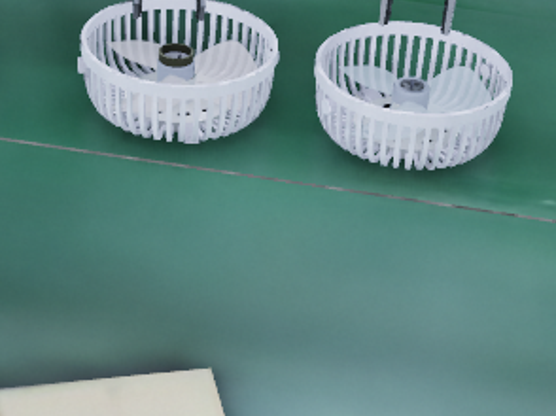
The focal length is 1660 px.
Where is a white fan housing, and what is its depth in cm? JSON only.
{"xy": [348, 116], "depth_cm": 129.3}
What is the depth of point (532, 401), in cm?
109.6
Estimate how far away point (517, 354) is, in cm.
113.6
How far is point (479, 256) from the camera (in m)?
1.23
